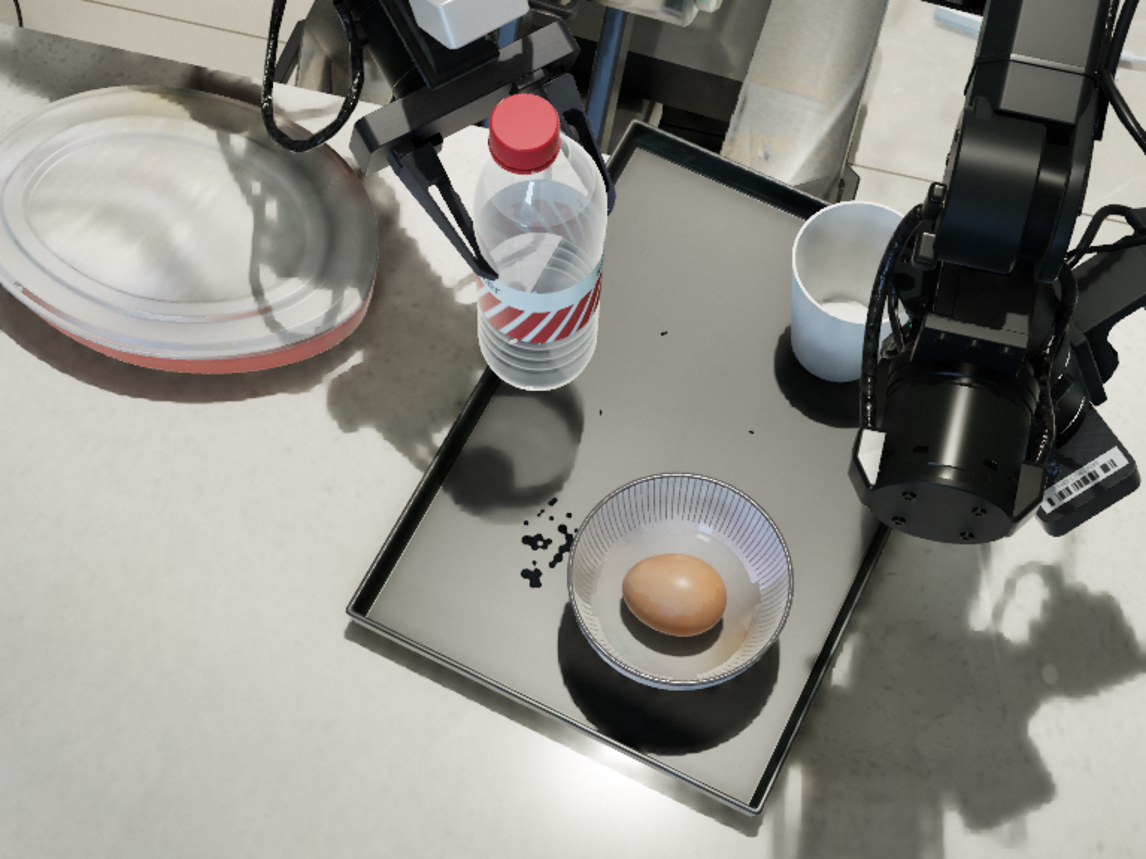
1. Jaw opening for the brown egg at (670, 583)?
54mm
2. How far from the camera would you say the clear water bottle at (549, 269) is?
927mm
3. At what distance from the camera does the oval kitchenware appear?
1117mm
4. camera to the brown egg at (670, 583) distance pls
1016mm
